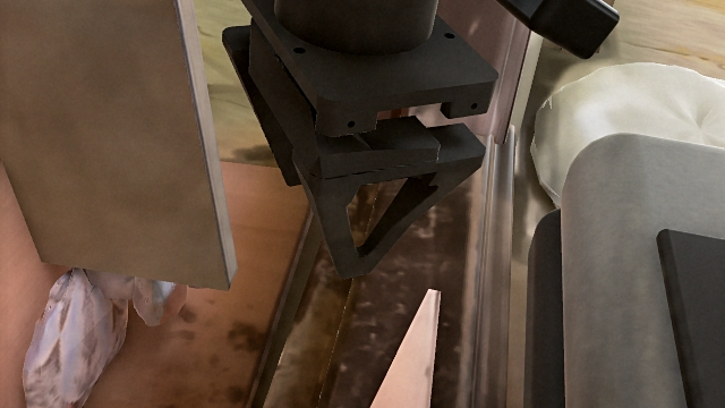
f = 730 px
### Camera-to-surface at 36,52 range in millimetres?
It's about 347mm away.

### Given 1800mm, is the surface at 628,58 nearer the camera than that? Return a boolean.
True

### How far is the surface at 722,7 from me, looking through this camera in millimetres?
About 1212mm.

